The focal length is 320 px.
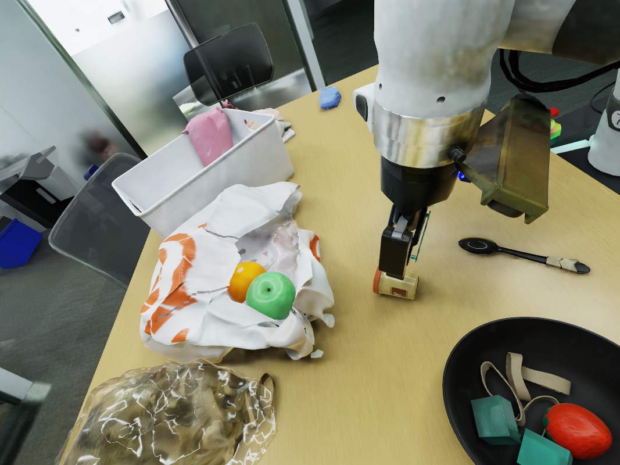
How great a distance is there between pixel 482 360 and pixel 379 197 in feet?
1.201

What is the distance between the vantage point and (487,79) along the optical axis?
23.9cm

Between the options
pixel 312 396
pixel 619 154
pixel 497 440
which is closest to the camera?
pixel 497 440

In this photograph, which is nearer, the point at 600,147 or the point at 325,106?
the point at 600,147

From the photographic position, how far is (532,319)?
0.342 m

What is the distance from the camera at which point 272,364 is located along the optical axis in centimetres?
47.6

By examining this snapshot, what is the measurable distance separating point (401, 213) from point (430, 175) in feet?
0.179

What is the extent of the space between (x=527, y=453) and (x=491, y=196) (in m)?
0.235

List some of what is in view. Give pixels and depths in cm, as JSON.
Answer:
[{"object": "chair", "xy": [273, 68], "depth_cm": 207.4}, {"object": "pink cloth", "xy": [215, 125], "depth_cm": 90.4}, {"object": "red strawberry", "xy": [591, 443], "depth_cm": 27.9}]

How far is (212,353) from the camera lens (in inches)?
16.93

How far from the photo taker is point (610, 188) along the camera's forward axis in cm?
64.4

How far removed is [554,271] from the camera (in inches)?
17.25

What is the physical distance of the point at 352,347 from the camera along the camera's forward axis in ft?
1.491

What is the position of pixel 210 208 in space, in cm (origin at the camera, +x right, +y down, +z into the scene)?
(-20.1, -4.7, 63.4)

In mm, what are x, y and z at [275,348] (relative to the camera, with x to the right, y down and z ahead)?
(-54, 178, 493)

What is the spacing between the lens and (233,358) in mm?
505

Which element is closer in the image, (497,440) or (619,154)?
(497,440)

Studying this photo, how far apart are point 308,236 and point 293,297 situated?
0.129 metres
